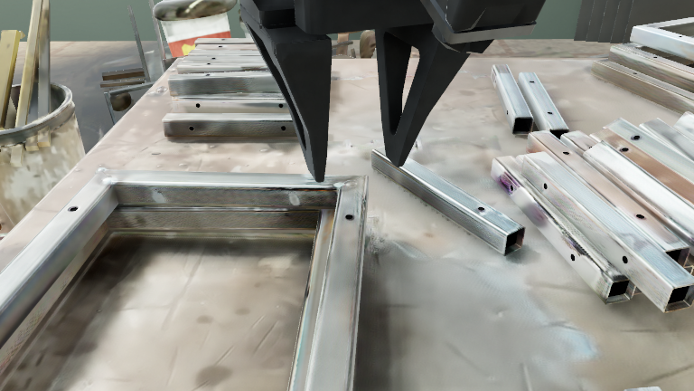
### Assess if the short steel tube near (658, 273) is at a larger distance from the camera than the loose steel tube near (503, 242). True or false?
false

### Assess if the surface at (348, 234) is at a larger distance from the camera than the surface at (172, 111). True or false?
false

### Assess if the surface at (238, 136) is at a larger distance from the camera than the surface at (320, 265). True or false?
true

### Assess if the surface at (59, 161) is at a larger distance from the camera than the surface at (613, 137). True or false?
true

### What is the distance between the camera and the surface at (342, 251) (cm)? Digits only.
24.6

